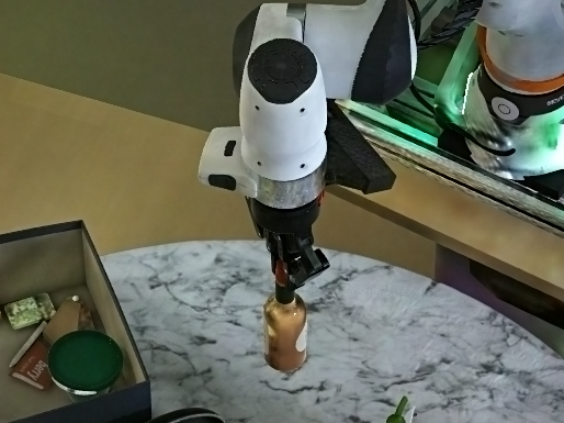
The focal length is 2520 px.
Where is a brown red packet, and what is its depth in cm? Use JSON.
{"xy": [26, 370], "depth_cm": 305.9}
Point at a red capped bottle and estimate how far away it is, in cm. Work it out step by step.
Position in the image: (279, 356)
Edges: (263, 325), (306, 325)
Span in the image = 306 - 263 = 43 px
Physical span ≈ 4.9 cm
Depth = focal length × physical span / span in the image = 2520 × 4.9 / 43 = 287.2 cm
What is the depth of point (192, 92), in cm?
435.7
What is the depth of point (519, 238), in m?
3.103
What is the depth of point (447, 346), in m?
3.071
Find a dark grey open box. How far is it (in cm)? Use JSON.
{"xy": [0, 420], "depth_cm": 301.9}
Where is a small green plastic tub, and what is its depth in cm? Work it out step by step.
Position in the image: (81, 371)
Edges: (50, 374), (121, 352)
Span in the image = √((121 - 50)² + (374 - 352)²) = 74 px
Physical span ≈ 8.9 cm
Depth = focal length × physical span / span in the image = 2520 × 8.9 / 74 = 303.1 cm
